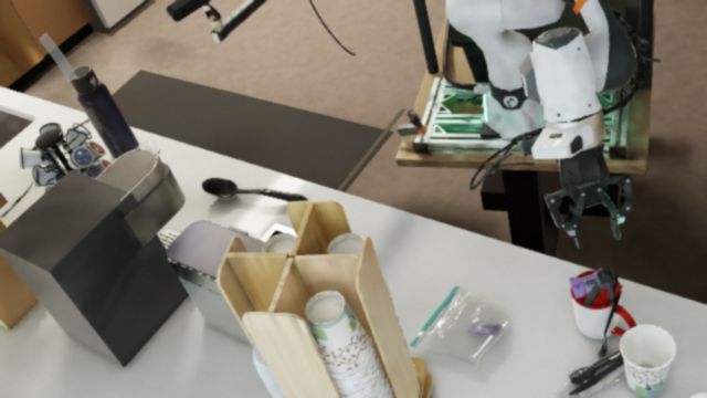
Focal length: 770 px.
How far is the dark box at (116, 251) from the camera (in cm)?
164.3
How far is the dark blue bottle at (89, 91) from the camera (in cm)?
203.7
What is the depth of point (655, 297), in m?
1.475
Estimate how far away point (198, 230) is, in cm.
159.2
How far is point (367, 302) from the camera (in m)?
1.108
